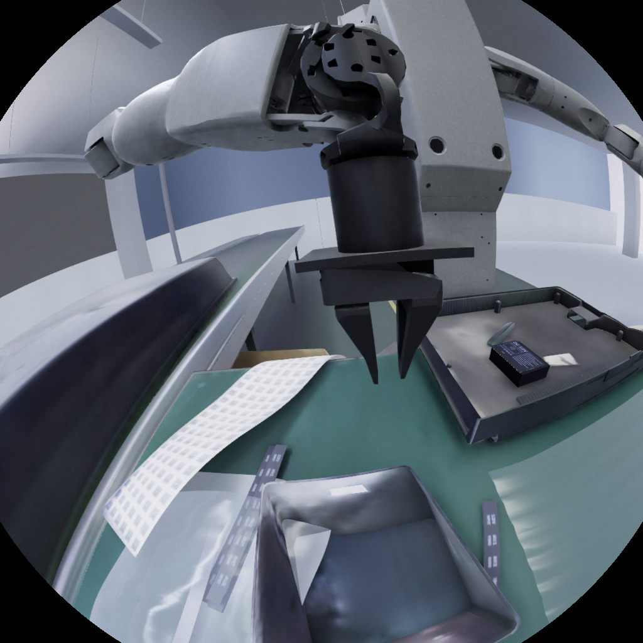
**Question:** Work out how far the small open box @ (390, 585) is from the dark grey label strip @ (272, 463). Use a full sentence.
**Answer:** As the crow flies, the small open box @ (390, 585) to the dark grey label strip @ (272, 463) is 0.152 m.

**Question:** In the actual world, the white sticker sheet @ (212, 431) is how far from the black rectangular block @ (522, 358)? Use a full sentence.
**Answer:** In the real scene, the white sticker sheet @ (212, 431) and the black rectangular block @ (522, 358) are separated by 0.380 m, point to point.

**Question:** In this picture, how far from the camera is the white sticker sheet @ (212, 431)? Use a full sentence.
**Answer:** Seen from the camera, the white sticker sheet @ (212, 431) lies at a depth of 0.244 m.

